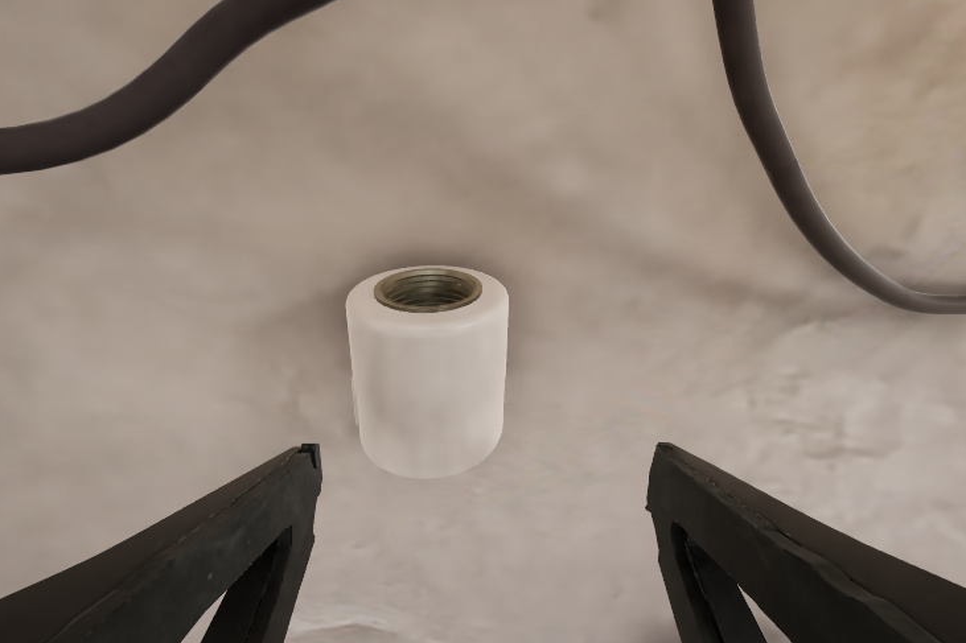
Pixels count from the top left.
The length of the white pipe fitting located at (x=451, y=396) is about six centimetres.
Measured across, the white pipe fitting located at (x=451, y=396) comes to four centimetres.
